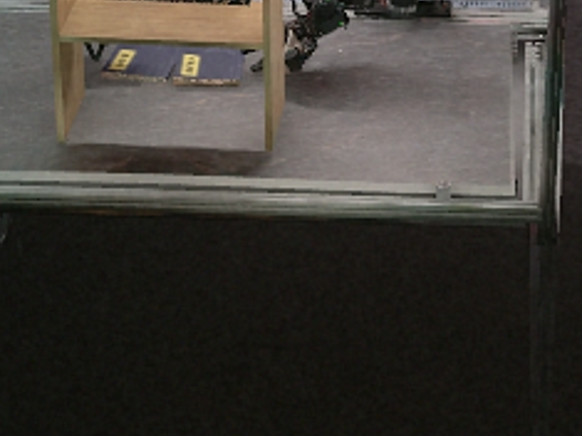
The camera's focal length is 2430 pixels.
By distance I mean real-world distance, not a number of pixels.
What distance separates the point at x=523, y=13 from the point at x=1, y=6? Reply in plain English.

Taking depth into account, the point at x=523, y=13 and the point at x=1, y=6 are 1.09 m apart.

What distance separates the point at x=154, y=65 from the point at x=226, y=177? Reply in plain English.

Taking depth into account, the point at x=154, y=65 and the point at x=226, y=177 are 0.48 m apart.

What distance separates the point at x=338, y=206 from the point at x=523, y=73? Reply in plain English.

Taking depth into account, the point at x=338, y=206 and the point at x=523, y=73 are 0.76 m apart.

